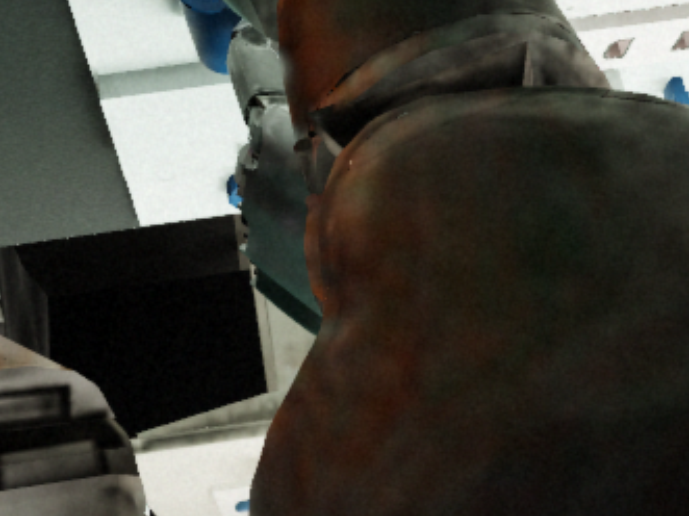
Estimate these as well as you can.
range delta the point at (190,75) minus the point at (521,254) (centimeters): 52.9
range delta the point at (629,5) minus the point at (563,111) (centimeters): 52.4
range delta the point at (36,42) minus the point at (3,502) (centimeters): 49.7
the point at (386,209) depth value (centimeters): 7.0
Distance (the point at (36,42), the point at (190,75)) (centimeters): 7.7
Distance (the point at (563,111), the point at (521,254)) (centimeters): 1.4
